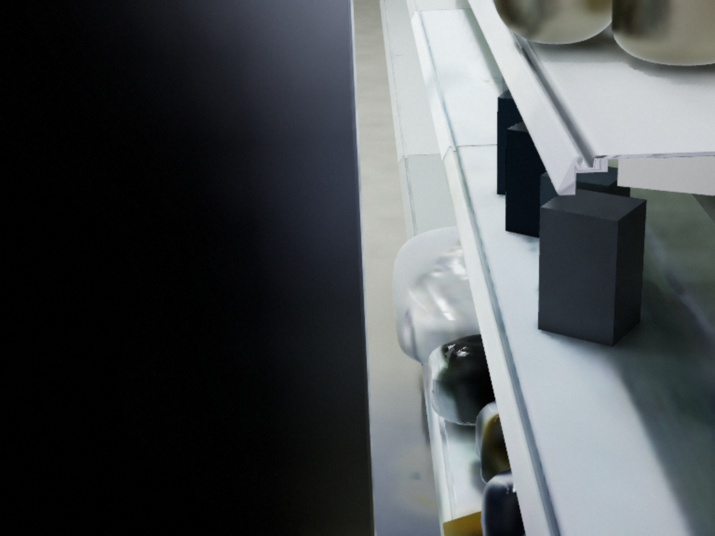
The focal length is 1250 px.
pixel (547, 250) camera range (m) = 1.39
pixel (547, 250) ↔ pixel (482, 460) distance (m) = 0.50
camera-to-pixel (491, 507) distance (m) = 1.57
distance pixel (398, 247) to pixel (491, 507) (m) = 1.56
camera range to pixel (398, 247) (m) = 3.09
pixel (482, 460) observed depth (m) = 1.80
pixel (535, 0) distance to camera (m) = 1.14
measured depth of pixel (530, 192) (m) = 1.68
